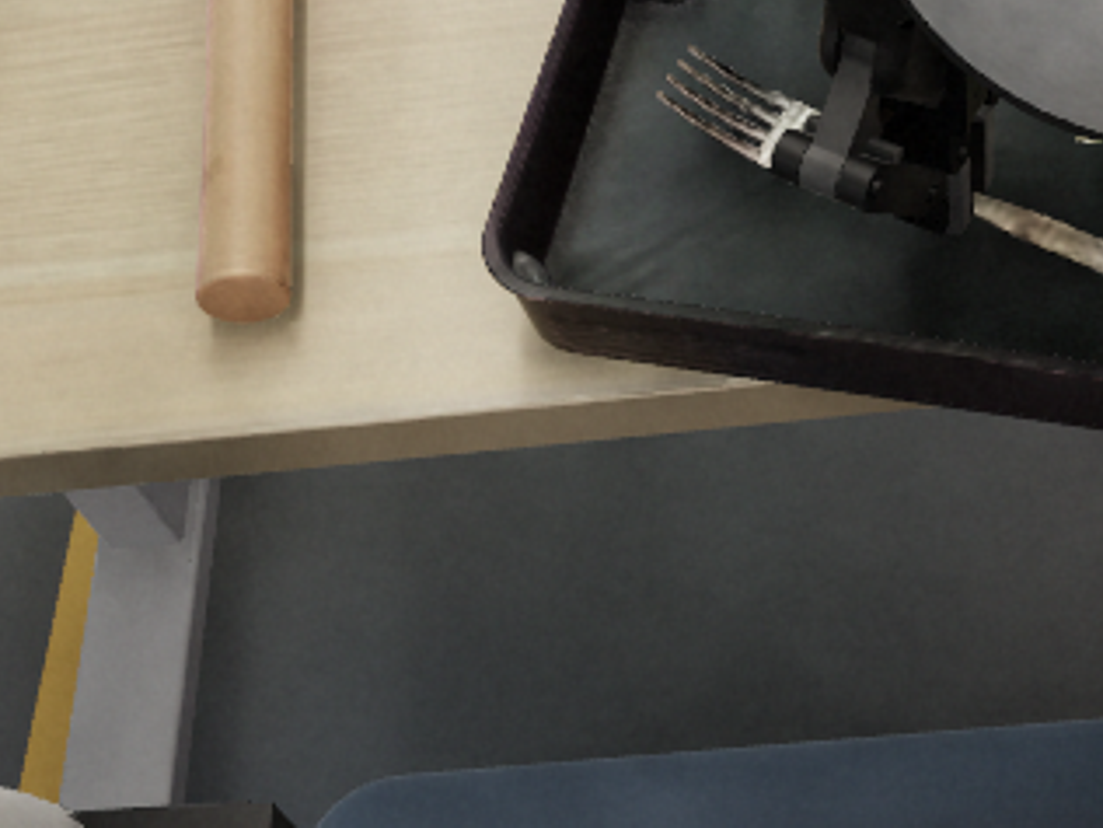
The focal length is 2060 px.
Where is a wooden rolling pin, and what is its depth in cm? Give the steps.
Position in the image: (246, 200)
Opposite edges: (205, 6), (293, 8)
Apparent size = √((293 - 205)² + (8 - 6)²) = 88 px
Physical size ≈ 2.6 cm
Depth = focal length × physical size / apparent size = 2060 × 2.6 / 88 = 60.9 cm
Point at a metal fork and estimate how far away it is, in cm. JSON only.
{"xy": [1097, 260], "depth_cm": 55.2}
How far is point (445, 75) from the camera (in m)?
0.636
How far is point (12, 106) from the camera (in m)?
0.645
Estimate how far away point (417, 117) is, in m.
0.628
